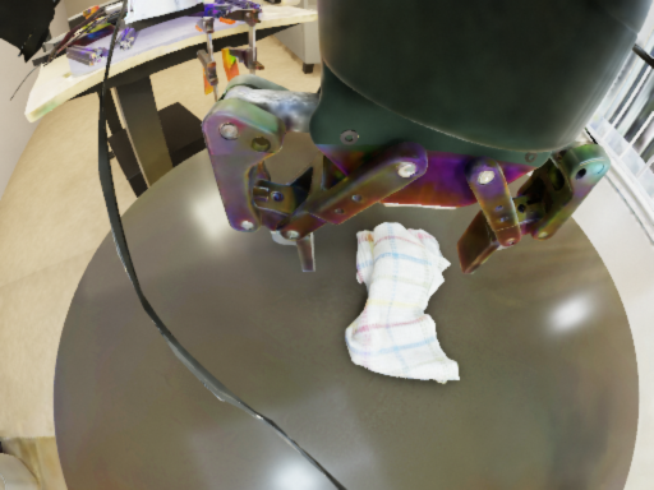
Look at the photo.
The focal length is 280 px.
> fingertips—the white checkered cloth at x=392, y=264 distance?
157 millimetres
> how much left or right till im lined up with the spot at x=115, y=290
left: 322 millimetres
> Please find the distance between the spot at x=125, y=434 and the gripper's fingertips.
332 millimetres
> wrist camera: gripper needs up or down to point at the spot at x=390, y=338?
down
> Tool tip moves 200 millimetres along its heading. Still short of the spot at x=390, y=338 afterwards? (Y/N)
N
> Checking alignment with the spot at x=390, y=338: does the arm go left or right?
right
> The spot at x=115, y=290: how far in front of the fingers, along the direction the hand points?
124 millimetres
